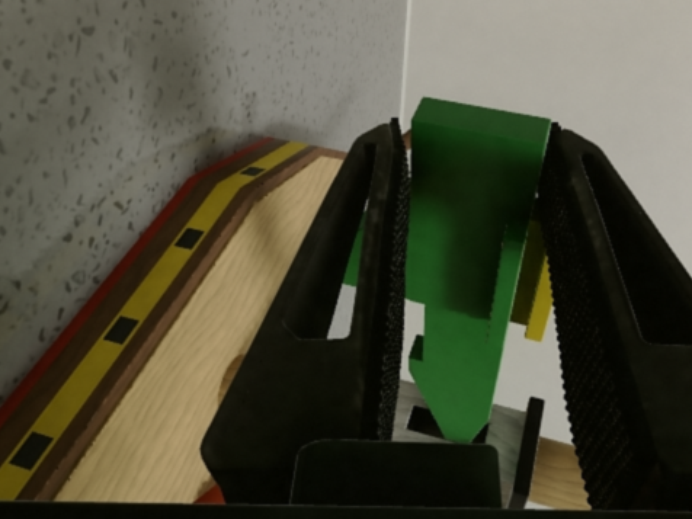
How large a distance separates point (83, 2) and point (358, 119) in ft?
0.736

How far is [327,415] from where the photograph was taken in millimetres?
70

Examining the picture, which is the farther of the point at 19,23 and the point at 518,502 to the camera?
the point at 518,502

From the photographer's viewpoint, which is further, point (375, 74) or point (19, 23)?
point (375, 74)

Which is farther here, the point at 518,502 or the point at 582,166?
the point at 518,502

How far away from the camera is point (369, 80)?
37.2 cm

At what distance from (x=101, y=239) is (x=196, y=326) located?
3.6 centimetres

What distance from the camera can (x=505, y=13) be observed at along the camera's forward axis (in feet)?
1.289

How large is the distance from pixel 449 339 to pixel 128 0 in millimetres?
122

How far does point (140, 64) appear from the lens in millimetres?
180

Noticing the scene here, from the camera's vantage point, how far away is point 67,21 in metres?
0.153

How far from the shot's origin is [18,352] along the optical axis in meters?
0.163

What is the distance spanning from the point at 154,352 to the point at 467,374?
0.083 m

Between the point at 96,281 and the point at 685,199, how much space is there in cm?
38.3

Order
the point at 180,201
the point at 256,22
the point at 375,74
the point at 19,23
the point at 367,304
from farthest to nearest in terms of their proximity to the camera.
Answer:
the point at 375,74 → the point at 256,22 → the point at 180,201 → the point at 19,23 → the point at 367,304

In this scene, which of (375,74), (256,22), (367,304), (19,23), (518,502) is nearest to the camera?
(367,304)

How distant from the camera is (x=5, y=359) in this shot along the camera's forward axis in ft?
0.525

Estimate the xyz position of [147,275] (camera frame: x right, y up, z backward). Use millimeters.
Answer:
(-56, -4, -186)

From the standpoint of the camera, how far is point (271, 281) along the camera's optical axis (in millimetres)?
235

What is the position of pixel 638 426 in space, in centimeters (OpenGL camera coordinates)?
(3.2, -1.8, -6.6)

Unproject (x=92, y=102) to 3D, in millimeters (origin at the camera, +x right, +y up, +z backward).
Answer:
(-64, 40, -166)

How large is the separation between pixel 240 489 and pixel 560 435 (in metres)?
0.559

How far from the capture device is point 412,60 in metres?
0.432
